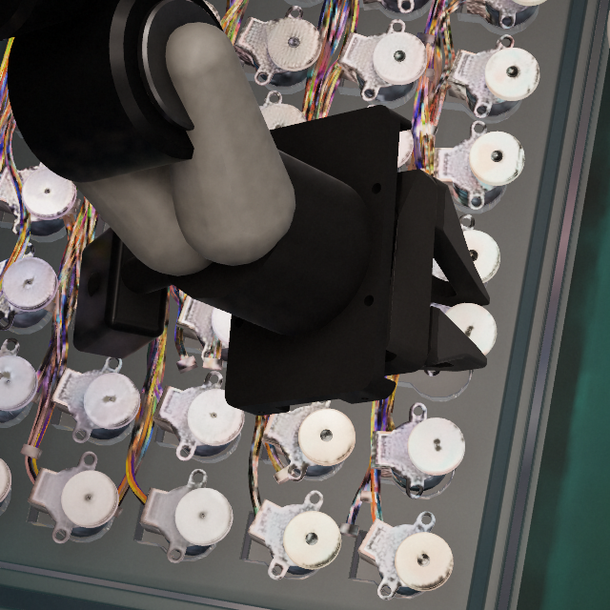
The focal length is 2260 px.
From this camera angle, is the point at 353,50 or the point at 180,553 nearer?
the point at 180,553

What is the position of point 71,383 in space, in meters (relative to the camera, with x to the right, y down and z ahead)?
(-0.092, 0.031, 0.890)

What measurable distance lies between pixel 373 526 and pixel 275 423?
0.056 metres

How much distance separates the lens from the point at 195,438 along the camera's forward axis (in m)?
0.878

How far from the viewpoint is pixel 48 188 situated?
2.971 feet

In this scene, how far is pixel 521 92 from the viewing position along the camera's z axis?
899 mm

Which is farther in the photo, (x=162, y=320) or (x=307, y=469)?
(x=307, y=469)

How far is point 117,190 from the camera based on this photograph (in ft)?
2.385

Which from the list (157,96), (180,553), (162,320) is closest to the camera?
(157,96)

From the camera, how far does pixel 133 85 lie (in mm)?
681

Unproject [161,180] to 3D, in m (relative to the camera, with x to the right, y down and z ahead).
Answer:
(-0.046, -0.040, 0.727)

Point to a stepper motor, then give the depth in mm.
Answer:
(397,456), 869 mm

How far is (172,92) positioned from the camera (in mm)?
689

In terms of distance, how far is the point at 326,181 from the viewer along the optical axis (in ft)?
2.475

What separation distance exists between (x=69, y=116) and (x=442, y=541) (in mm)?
246

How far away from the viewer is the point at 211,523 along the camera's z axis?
2.815 ft

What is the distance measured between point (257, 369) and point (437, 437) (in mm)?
110

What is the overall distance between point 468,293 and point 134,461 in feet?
0.493
